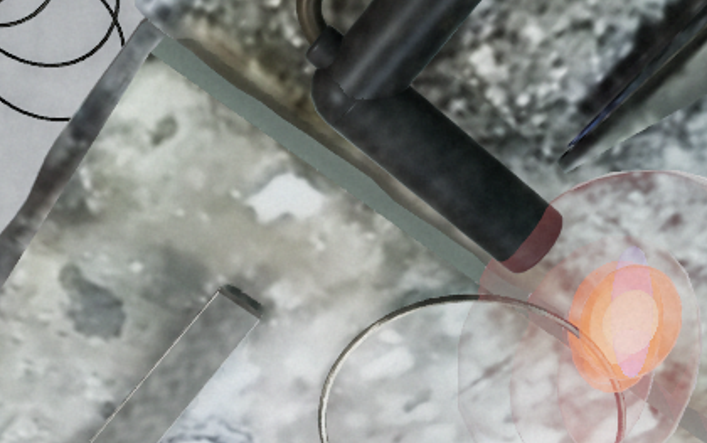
1. Calculate the distance from the surface at (x=290, y=27) to the surface at (x=680, y=59). Tell me briefly.
The distance is about 6.6 centimetres.
2. how far away is the surface at (x=542, y=21) from the camera in this shot
Tell me briefly.
About 17.4 centimetres.
3. I'd like the distance from the camera to the surface at (x=696, y=26). Tell me briefly.
Roughly 16.6 centimetres.
4. please estimate depth for the surface at (x=335, y=95)
Tell me briefly.
It's about 16.9 centimetres away.
5. How far does the surface at (x=680, y=59) lie from the point of view of this shot? Tell me briefly.
16.4 centimetres.
6. How far from the camera would you say the surface at (x=293, y=49) is? Tell me briefly.
18.1 centimetres, roughly.
